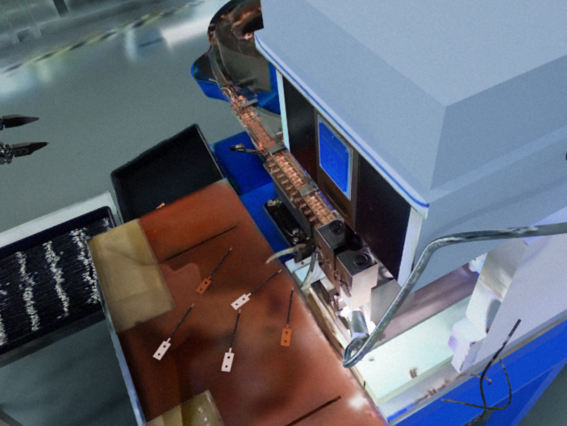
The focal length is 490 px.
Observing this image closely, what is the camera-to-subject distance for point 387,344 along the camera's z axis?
0.717 meters

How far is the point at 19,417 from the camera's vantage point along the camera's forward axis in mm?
1510

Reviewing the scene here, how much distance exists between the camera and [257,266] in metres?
0.871

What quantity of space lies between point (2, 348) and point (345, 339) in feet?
2.604

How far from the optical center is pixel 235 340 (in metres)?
0.781

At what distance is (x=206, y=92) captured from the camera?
43.33 inches

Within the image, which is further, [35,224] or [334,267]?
[35,224]

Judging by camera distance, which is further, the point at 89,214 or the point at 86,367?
the point at 86,367

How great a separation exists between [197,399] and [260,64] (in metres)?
0.647

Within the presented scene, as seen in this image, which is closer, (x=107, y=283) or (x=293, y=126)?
(x=293, y=126)

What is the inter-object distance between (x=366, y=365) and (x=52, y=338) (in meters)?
0.773

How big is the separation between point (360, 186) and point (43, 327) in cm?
91.2

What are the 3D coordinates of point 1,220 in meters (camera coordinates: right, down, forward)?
(-1.194, 0.032, 2.075)

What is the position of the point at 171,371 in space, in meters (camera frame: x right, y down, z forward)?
(-0.172, 0.243, 0.756)

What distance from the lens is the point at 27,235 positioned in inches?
52.45

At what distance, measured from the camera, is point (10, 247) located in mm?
1269

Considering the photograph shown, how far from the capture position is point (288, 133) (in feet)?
1.986
